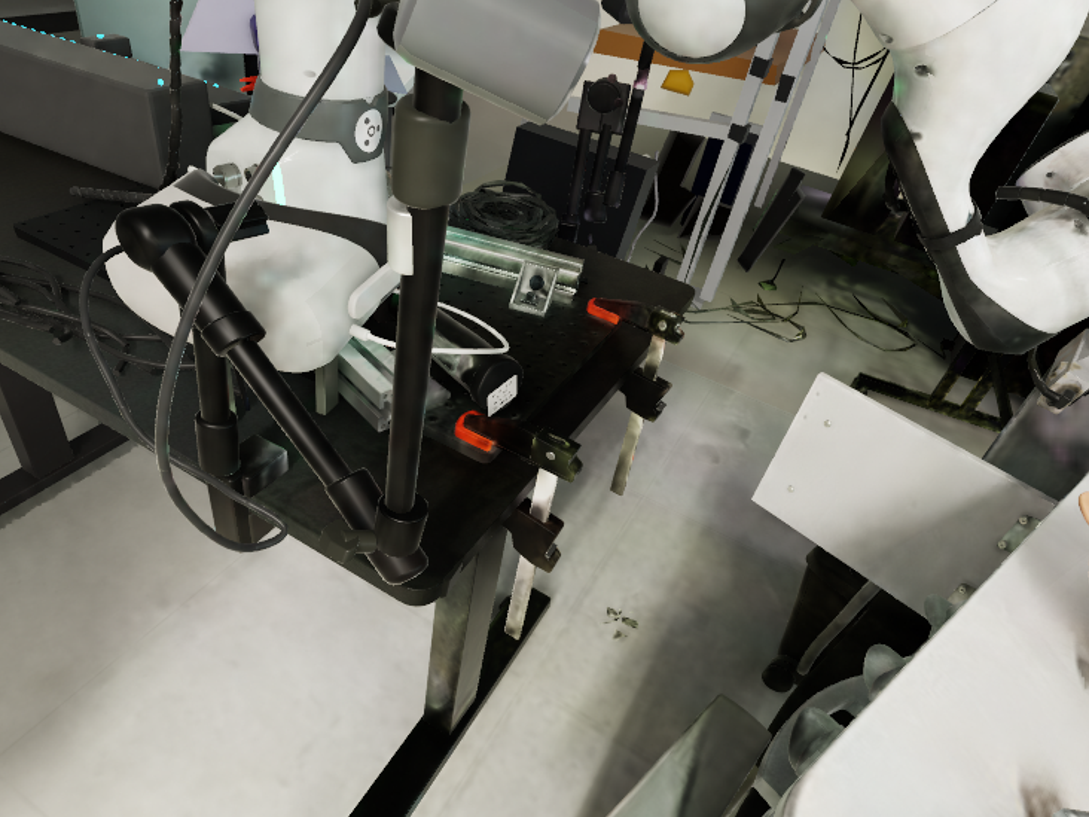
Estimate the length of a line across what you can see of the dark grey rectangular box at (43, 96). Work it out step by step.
Actual size ≈ 14.1 cm
Edges: (27, 141), (65, 38)
Size in pixels = √((65 - 27)² + (141 - 38)²) = 110 px
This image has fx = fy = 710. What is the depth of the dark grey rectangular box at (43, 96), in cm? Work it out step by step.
Depth = focal length × actual size / size in pixels = 710 × 14.1 / 110 = 91.0 cm
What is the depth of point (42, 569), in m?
1.34
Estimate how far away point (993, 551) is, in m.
0.67
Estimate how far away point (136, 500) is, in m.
1.49
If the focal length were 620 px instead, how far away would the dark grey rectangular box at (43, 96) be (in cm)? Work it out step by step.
Depth = focal length × actual size / size in pixels = 620 × 14.1 / 110 = 79.5 cm
